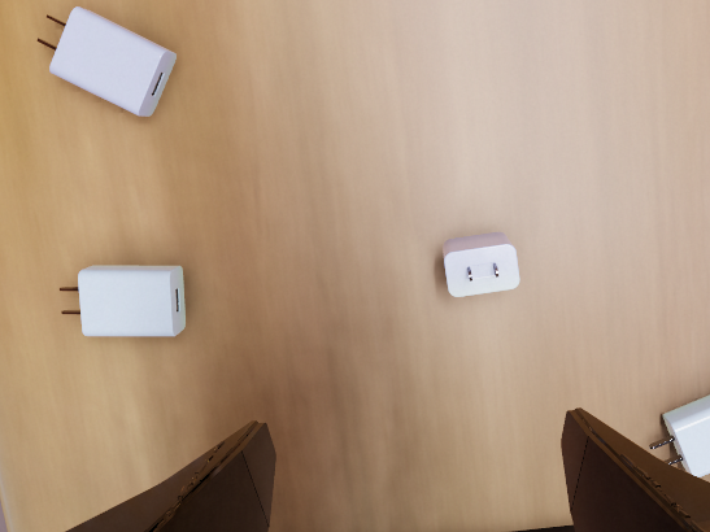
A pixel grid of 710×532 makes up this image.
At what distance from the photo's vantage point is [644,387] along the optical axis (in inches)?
17.15

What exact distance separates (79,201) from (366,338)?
171 mm

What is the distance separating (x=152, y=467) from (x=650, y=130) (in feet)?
1.111

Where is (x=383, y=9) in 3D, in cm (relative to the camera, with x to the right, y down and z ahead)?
(1.6, -13.3, 41.6)

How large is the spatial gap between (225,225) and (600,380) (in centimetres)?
22.7

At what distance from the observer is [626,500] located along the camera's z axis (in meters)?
0.103

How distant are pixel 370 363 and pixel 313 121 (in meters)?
0.137

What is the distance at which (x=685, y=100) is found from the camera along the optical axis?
16.03 inches

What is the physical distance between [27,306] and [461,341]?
24.1cm

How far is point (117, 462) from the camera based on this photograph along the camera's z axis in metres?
0.474

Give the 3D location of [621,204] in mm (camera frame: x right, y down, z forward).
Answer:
(145, -34, 420)

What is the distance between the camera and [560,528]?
45.2 centimetres

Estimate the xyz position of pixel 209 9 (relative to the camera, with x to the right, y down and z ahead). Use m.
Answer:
(-0.074, -0.133, 0.425)

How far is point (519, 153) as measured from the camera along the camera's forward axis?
0.421 m

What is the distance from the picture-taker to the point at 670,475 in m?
0.098

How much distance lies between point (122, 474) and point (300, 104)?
23.6 cm

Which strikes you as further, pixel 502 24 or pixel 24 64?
pixel 24 64

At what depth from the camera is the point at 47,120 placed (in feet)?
1.455

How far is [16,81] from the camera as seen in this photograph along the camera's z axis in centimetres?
44.1
